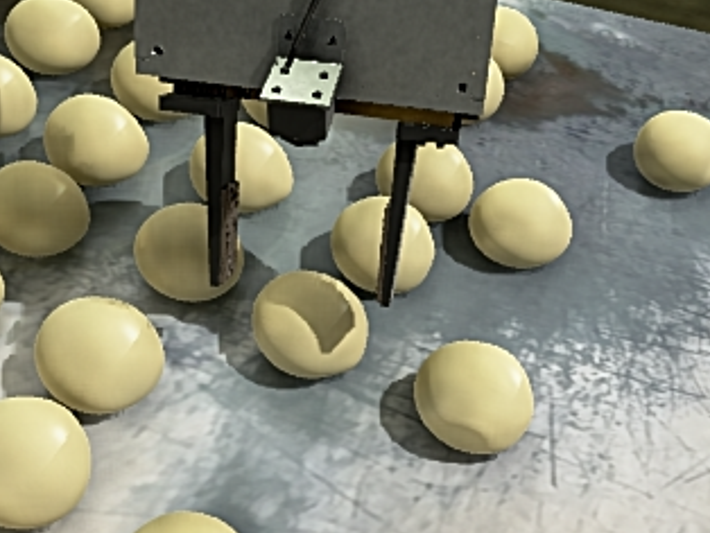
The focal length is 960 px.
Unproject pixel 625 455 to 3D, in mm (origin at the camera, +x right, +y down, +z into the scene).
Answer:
(134, 94, 460)

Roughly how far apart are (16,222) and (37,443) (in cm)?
15.9

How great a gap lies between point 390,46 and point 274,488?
0.668ft

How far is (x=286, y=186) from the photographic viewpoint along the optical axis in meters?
0.580

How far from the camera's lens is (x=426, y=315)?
1.732 feet

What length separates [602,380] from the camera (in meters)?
0.496

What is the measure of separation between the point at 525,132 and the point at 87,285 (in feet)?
0.988

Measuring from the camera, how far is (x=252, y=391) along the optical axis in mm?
486

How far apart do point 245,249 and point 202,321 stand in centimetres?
6.0

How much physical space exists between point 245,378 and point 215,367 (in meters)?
0.017

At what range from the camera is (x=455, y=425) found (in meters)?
0.442

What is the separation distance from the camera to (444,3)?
404 millimetres

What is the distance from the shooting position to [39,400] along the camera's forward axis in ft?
1.433

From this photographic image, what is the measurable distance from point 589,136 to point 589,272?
13.3 cm

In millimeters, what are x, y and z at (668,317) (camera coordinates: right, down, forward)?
(177, 29, 530)

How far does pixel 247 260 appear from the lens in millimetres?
556

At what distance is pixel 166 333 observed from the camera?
51.4 centimetres

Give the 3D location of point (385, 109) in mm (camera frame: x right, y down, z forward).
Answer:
(14, -66, 421)
